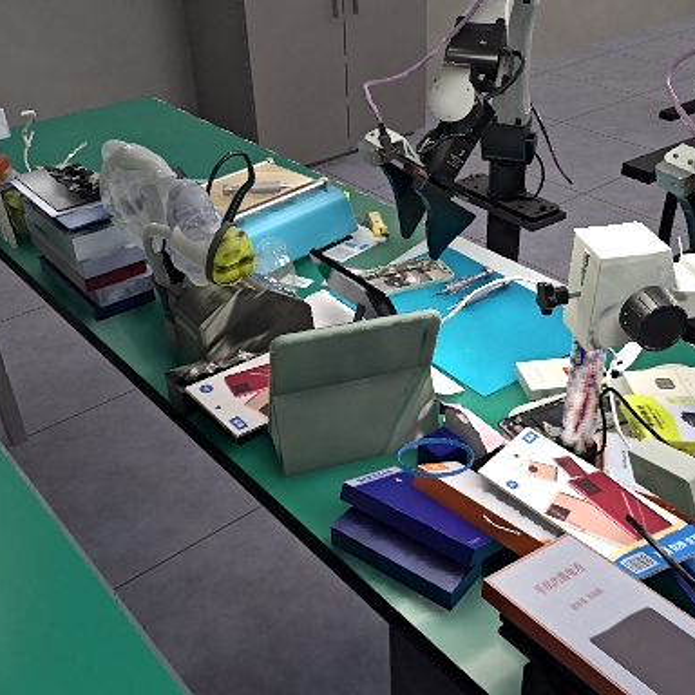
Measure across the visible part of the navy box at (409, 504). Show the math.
Real size ~ 14.9 cm
Endpoints: (358, 477), (497, 551)
Apparent size = sqrt((497 - 358)**2 + (551 - 477)**2) = 157 px
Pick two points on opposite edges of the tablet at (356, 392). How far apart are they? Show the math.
Real size ~ 17.8 cm
Endpoints: (268, 408), (432, 379)
Apparent size = sqrt((432 - 268)**2 + (408 - 379)**2) = 167 px
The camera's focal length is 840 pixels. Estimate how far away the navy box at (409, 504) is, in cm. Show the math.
Depth = focal length * real size / apparent size = 840 * 14.9 / 157 = 79.7 cm
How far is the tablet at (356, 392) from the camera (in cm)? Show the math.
Depth = focal length * real size / apparent size = 840 * 17.8 / 167 = 89.5 cm
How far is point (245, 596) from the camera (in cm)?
168.7
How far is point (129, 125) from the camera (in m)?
1.831
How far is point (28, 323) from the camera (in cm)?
257.3
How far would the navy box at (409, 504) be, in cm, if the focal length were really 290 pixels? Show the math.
Depth = focal length * real size / apparent size = 290 * 14.9 / 157 = 27.5 cm
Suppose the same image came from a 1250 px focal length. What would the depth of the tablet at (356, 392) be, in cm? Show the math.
Depth = focal length * real size / apparent size = 1250 * 17.8 / 167 = 133.2 cm
